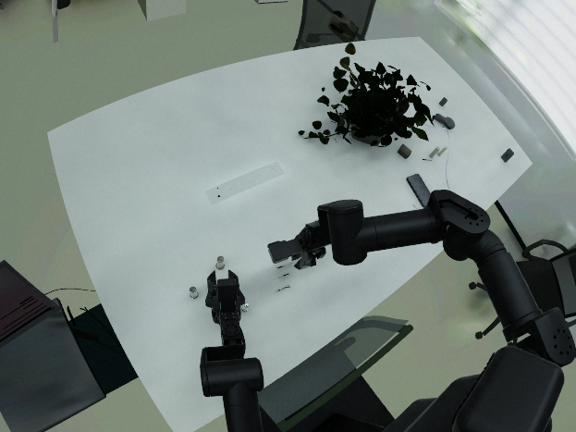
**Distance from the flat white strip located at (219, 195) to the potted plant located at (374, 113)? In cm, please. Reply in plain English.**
approx 69.9 cm

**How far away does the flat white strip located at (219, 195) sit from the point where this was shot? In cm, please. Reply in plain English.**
Roughly 105.7 cm.

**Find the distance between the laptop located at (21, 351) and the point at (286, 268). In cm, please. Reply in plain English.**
About 80.2 cm apart.

